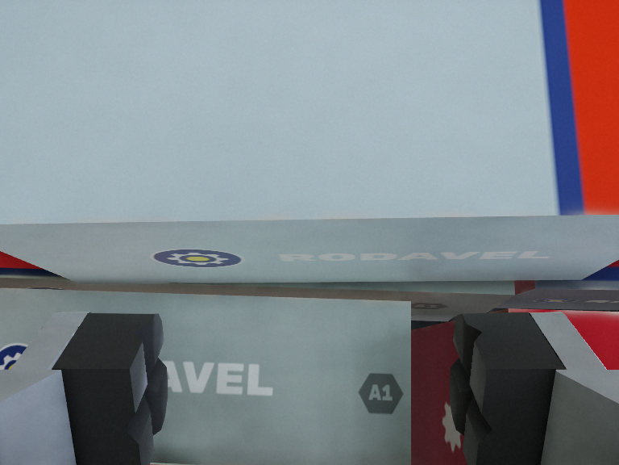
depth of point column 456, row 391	9.6 cm
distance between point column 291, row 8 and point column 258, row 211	3.7 cm
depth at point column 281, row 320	15.9 cm
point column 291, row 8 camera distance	11.5 cm
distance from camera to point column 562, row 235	11.5 cm
